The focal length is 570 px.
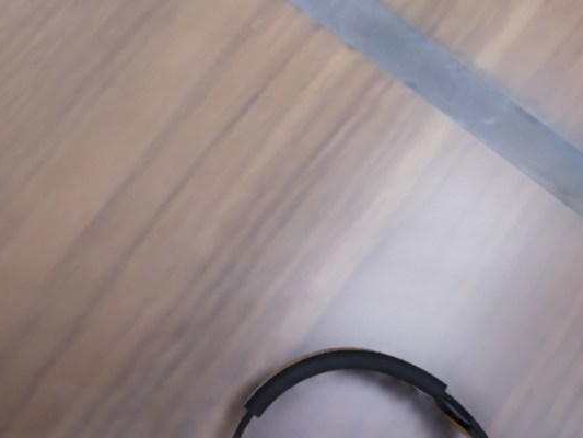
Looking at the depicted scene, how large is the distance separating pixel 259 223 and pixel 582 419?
0.109 m

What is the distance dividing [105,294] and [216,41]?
8.5cm

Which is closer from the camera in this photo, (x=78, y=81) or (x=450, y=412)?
(x=450, y=412)

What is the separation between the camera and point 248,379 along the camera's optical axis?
0.162m

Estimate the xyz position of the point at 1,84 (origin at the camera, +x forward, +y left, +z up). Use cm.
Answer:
(17.7, 8.9, 4.1)

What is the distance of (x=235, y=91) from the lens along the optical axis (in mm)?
177

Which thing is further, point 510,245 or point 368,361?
point 510,245

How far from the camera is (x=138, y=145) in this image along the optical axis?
0.571ft

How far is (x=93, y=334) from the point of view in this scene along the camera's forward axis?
16.4cm

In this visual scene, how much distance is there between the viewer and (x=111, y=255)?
16.8 cm

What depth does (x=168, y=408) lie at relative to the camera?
0.527 feet

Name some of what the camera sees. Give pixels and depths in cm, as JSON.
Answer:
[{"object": "black band", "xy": [420, 380], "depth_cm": 13.9}]

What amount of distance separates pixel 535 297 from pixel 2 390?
156 mm

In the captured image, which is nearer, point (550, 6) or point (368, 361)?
point (368, 361)

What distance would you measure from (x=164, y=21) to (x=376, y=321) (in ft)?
0.375

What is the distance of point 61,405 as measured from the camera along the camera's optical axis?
0.528 feet

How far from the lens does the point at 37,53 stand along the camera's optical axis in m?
0.179

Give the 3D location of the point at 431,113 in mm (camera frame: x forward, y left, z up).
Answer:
(175, -44, 33)
